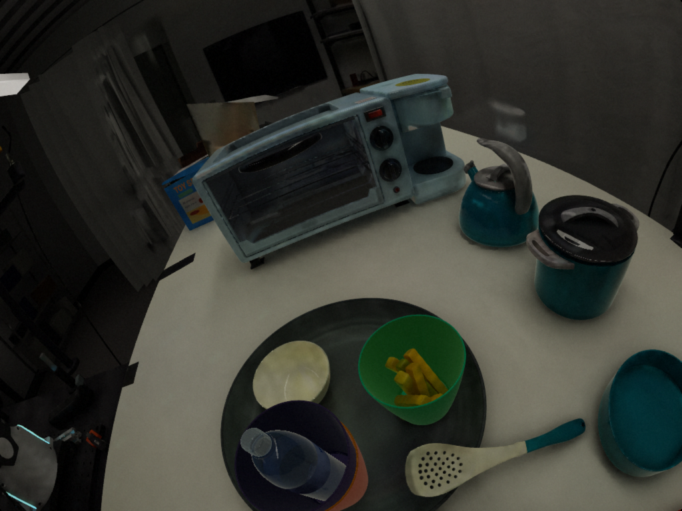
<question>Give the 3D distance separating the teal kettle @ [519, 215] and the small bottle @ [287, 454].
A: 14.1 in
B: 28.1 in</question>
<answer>A</answer>
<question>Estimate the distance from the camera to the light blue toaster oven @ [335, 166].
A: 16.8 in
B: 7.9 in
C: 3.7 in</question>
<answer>A</answer>
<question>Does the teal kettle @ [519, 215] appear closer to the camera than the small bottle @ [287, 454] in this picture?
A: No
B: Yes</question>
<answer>A</answer>
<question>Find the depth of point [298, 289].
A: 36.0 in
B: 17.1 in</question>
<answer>B</answer>
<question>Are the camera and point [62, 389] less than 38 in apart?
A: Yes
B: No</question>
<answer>A</answer>
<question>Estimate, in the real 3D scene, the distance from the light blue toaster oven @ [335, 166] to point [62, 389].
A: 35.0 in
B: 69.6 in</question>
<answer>A</answer>
